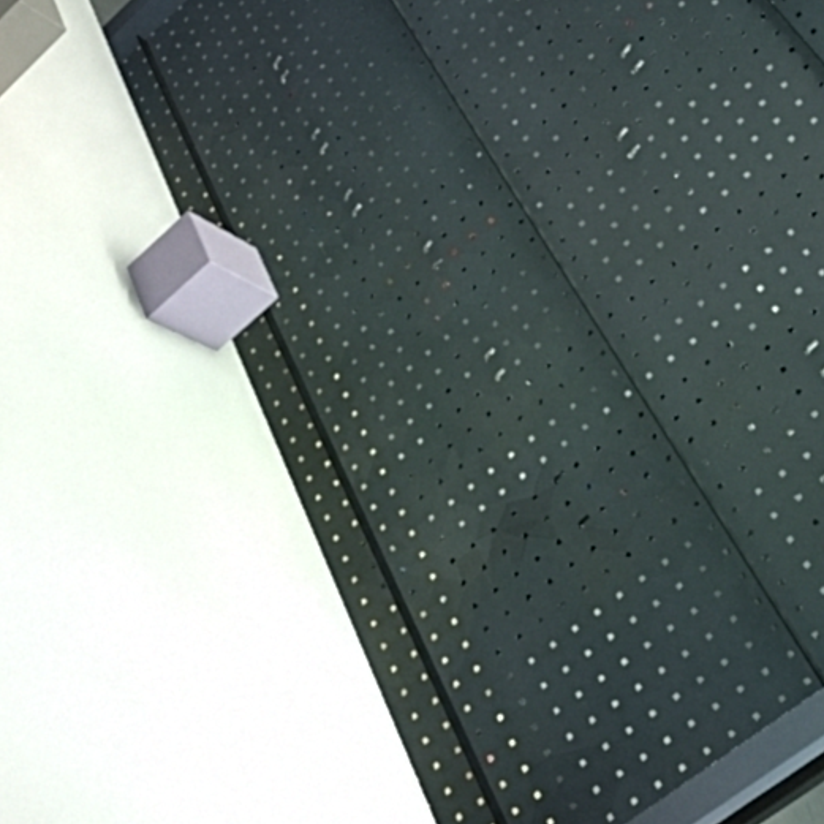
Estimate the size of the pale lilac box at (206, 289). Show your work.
True span ≈ 11.0 cm
Edge pixels: (158, 237), (242, 328)
Span in pixels = √((242 - 158)² + (328 - 237)²) = 124 px
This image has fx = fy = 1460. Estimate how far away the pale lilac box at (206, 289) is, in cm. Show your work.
Depth = focal length · true span / span in pixels = 1460 · 11.0 / 124 = 129.5 cm
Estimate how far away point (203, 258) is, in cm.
123.4
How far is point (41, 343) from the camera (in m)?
1.088
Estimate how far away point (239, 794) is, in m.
0.917
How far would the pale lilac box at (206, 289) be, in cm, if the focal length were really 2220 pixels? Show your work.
Depth = focal length · true span / span in pixels = 2220 · 11.0 / 124 = 196.9 cm
